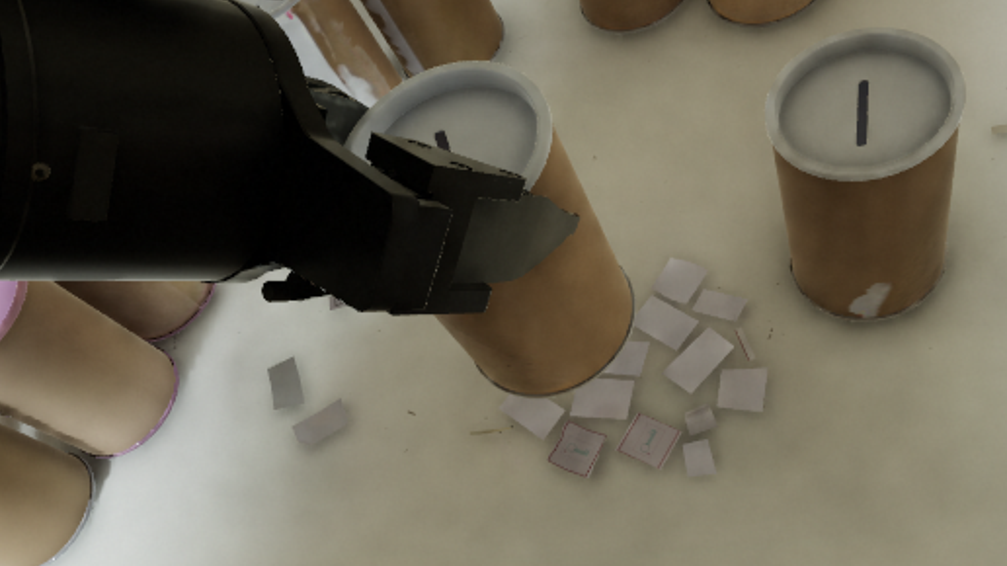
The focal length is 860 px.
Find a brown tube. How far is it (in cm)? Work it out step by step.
Pixel: (53, 342)
Opposite edges: (11, 417), (67, 290)
Apparent size = √((67 − 11)² + (417 − 290)²) = 139 px
Actual size ≈ 7.0 cm
Distance = focal length × actual size ÷ apparent size = 860 × 7.0 ÷ 139 = 43.3 cm
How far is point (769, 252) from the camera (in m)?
0.43
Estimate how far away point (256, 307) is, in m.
0.51
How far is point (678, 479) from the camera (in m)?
0.39
